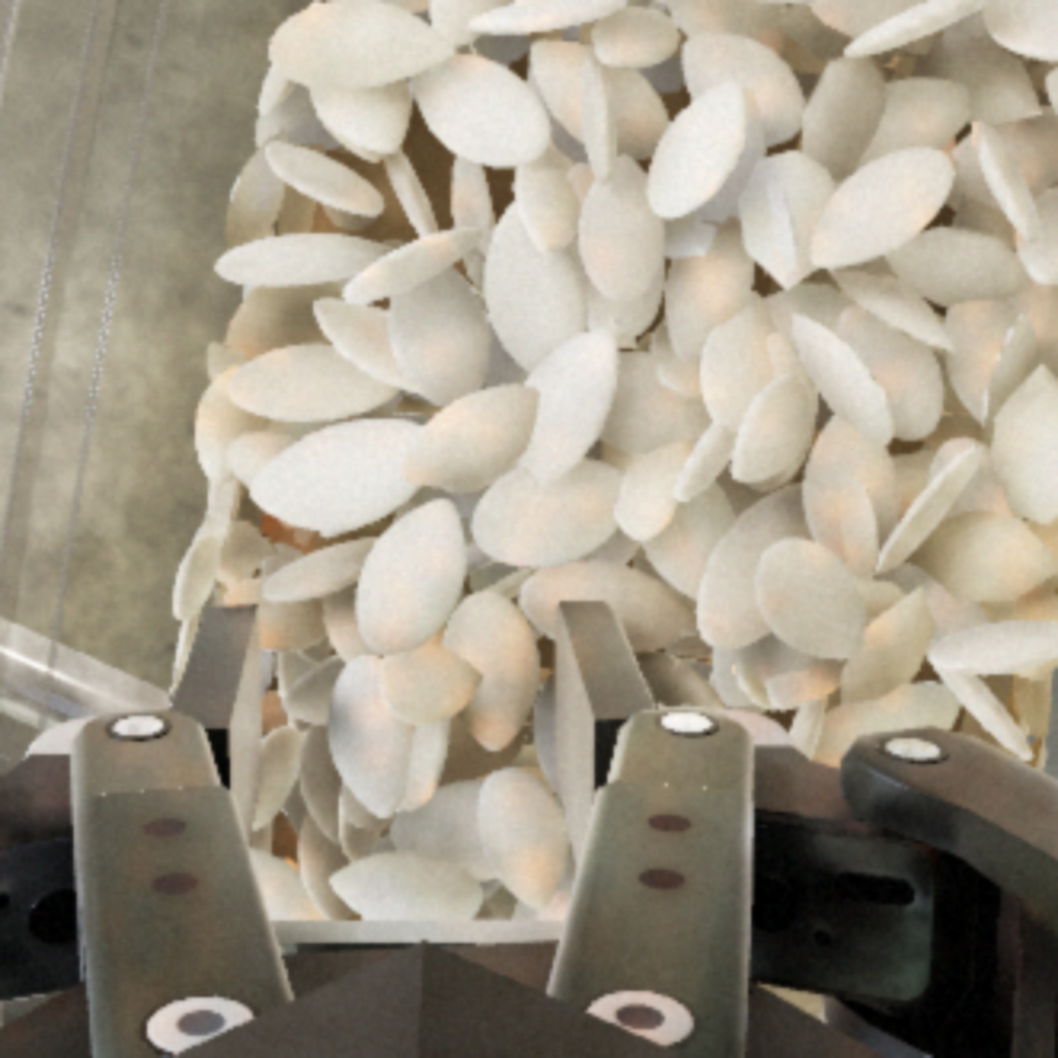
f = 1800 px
how long is the pumpkin seed at <455, 445>
I need it in centimeters. Digits only. 1.7
What depth would a depth sensor at the camera report for the pumpkin seed at <455, 445>? I need it in centimeters. Digits only. 19.9
